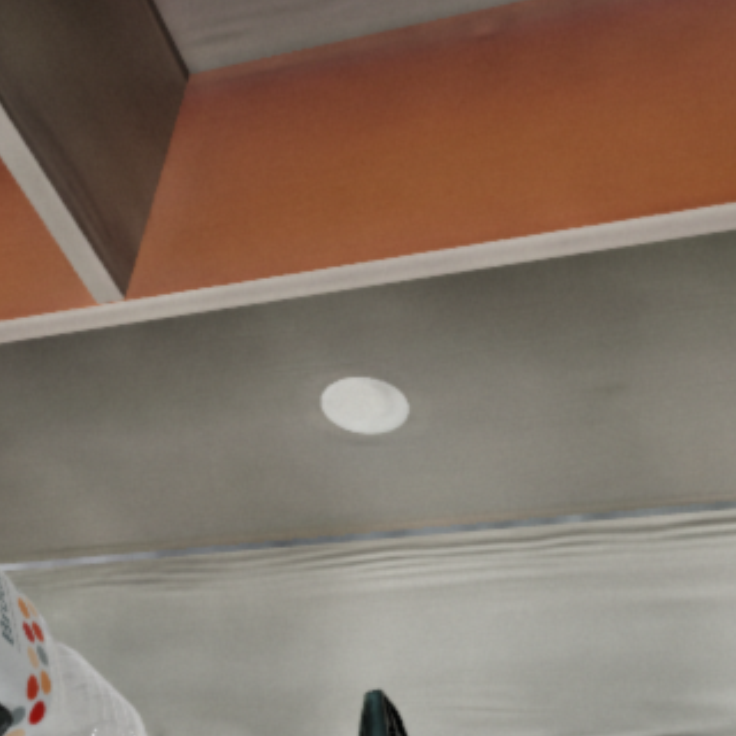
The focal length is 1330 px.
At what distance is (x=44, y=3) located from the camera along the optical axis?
0.448 m

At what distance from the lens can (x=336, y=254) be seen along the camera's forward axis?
17.82 inches

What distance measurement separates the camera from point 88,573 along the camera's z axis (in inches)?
33.63

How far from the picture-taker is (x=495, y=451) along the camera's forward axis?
735 mm

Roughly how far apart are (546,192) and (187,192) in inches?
5.64

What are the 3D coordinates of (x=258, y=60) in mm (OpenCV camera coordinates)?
(-46, -127, 551)

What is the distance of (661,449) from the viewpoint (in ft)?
2.354

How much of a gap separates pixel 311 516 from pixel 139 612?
12.7cm

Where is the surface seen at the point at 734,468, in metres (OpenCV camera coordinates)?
(0.197, 0.054, 0.723)

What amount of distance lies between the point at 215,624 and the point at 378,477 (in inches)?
5.45

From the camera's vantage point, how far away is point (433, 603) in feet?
2.491

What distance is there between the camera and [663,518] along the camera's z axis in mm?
751

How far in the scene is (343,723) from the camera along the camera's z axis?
0.725m

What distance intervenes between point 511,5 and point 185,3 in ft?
0.428

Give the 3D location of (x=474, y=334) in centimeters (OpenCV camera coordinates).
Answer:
(5.3, -1.6, 66.5)

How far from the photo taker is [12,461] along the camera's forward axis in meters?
0.793
